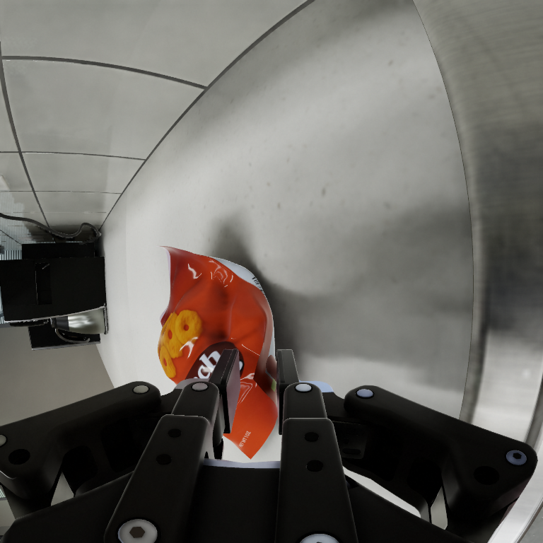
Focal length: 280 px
Operator: the depth at the spot at pixel (49, 298)?
Robot: 66.6 cm
Operator: Camera-to-spot at pixel (359, 58) range?
Robot: 10.8 cm
Operator: Along the viewing direction, how far away is the spot at pixel (72, 339)?
Robot: 82.6 cm
Operator: For this image, determine the depth of the spot at pixel (391, 347).
Robot: 10.9 cm
Operator: Work out how far the spot at pixel (359, 58) is from the spot at pixel (49, 298).
Robot: 93.6 cm
Operator: Please report the distance between the lens and the spot at pixel (329, 47).
Robot: 12.0 cm
